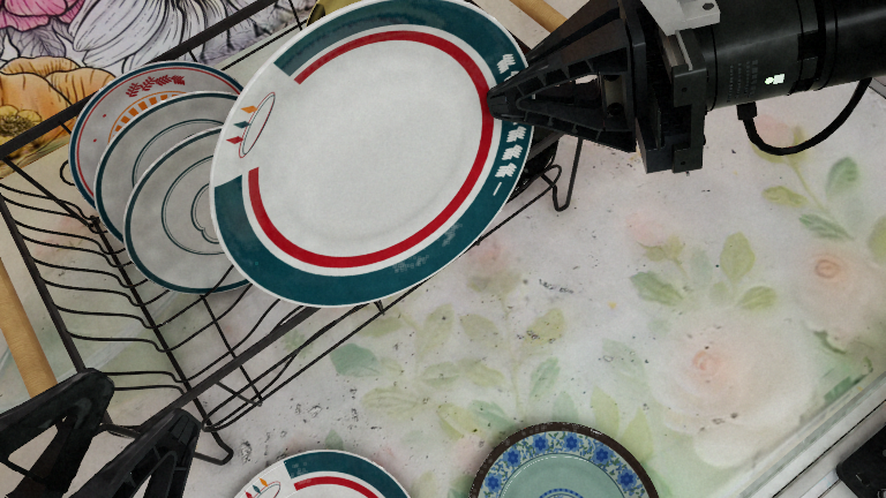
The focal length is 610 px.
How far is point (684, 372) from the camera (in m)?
0.542
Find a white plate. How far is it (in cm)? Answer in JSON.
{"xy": [368, 121], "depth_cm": 30.5}
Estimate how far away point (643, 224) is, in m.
0.612
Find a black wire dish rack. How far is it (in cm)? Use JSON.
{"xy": [53, 309], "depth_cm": 46.3}
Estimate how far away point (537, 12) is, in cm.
49.8
